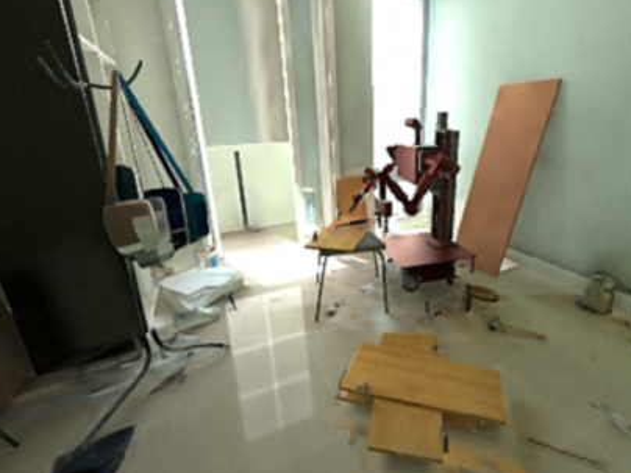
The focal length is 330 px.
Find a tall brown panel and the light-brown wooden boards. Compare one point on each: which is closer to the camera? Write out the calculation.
Tall brown panel: at (513, 113), depth: about 241.9 cm
Light-brown wooden boards: at (419, 425), depth: about 124.9 cm
Depths: 124.9 < 241.9
Closer to the camera: light-brown wooden boards
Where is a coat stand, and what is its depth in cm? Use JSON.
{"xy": [156, 222], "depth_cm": 125.5}
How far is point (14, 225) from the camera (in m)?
1.467
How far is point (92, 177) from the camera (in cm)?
153.9
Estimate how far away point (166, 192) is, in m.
1.299
